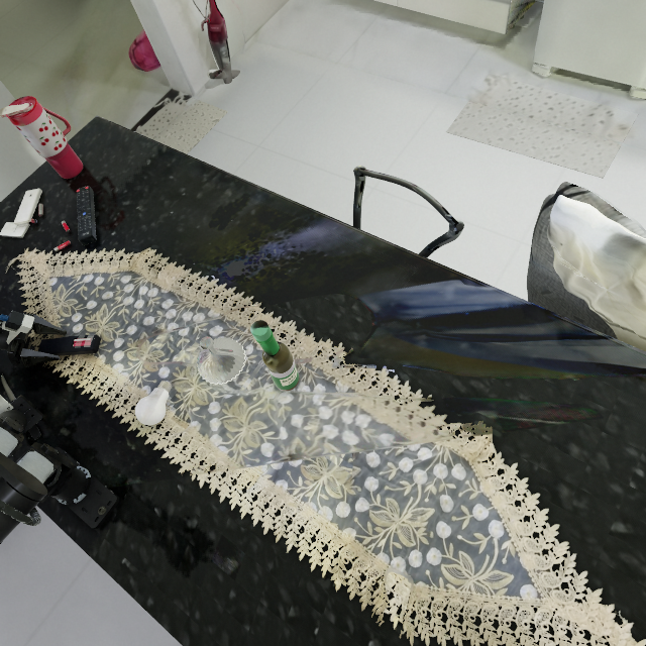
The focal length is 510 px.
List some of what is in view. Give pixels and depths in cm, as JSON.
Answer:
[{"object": "cherry print tumbler", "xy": [43, 143], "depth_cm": 138.3}, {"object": "black remote", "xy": [87, 236], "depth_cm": 133.9}, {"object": "olive oil bottle", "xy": [283, 372], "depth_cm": 97.1}, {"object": "white light bulb", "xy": [147, 409], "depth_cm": 101.3}, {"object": "floral table runner", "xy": [423, 525], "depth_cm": 87.3}]

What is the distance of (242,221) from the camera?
1.297 meters

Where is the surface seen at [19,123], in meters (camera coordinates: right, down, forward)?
(-0.793, -0.521, 1.322)

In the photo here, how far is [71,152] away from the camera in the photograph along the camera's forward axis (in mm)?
1461

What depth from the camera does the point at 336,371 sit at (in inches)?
41.03

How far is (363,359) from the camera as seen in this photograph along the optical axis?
3.439 ft

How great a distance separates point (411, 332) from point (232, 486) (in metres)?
0.471

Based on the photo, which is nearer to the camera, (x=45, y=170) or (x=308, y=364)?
(x=308, y=364)

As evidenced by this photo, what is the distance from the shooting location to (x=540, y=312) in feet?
3.379

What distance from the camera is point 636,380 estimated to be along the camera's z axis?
0.931 m

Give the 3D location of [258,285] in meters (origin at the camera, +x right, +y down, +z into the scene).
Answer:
(-0.151, -0.089, 1.189)

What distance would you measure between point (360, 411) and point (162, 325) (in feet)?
1.689

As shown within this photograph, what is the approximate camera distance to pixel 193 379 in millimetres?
1094

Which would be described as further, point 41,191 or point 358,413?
point 41,191

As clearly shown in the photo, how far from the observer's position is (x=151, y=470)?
101.2 cm

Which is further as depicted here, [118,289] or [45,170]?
[45,170]

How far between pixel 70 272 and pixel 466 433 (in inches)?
41.48

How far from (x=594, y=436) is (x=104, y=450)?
0.951m
